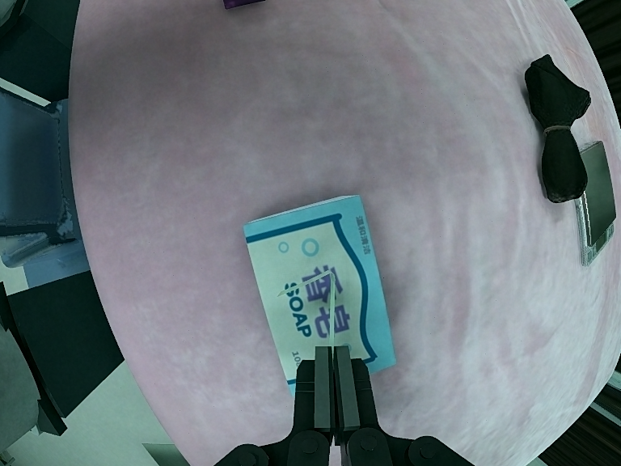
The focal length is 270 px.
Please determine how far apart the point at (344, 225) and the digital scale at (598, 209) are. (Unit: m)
0.307 m.
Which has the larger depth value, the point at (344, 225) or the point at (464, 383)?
The point at (464, 383).
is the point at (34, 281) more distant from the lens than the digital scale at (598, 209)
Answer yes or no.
Yes.
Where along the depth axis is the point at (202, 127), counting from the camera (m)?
0.150 m.
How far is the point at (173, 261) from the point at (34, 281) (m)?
0.713 m.
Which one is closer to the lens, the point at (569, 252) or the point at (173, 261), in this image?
The point at (173, 261).
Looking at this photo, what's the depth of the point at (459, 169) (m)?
0.168 m.
